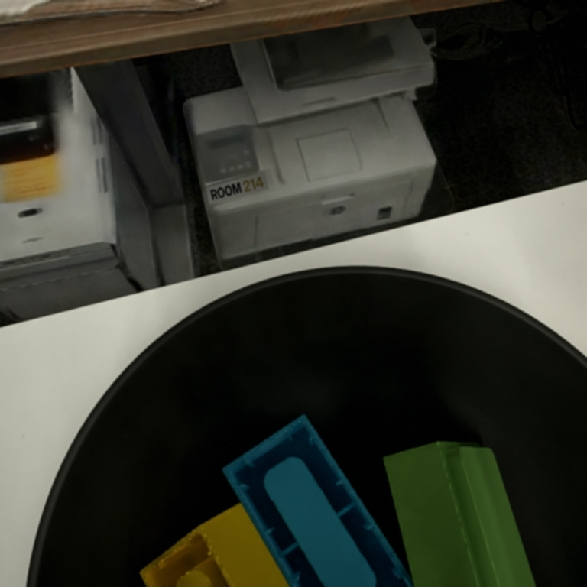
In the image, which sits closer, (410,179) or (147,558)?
(147,558)

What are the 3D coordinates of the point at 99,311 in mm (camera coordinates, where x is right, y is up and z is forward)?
(-80, -7, 243)

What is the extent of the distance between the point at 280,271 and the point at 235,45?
3.056 feet

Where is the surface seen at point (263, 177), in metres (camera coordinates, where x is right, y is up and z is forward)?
(-0.050, 0.192, 0.972)

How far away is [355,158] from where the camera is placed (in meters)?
0.981

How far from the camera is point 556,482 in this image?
0.189 metres

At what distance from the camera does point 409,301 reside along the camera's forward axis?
0.597 feet

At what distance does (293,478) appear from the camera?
7.29 inches

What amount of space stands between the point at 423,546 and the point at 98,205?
0.737m

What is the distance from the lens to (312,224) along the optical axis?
93.6 cm

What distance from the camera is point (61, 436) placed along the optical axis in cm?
22.4

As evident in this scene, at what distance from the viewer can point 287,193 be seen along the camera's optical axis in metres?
0.960

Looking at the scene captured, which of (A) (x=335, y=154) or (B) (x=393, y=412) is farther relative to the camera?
(A) (x=335, y=154)

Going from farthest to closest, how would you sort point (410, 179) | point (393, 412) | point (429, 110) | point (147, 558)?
point (429, 110)
point (410, 179)
point (393, 412)
point (147, 558)

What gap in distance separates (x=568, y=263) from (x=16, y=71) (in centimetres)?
38.3

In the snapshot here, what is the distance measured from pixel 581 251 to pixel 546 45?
3.746 feet

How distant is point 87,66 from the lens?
0.731 m
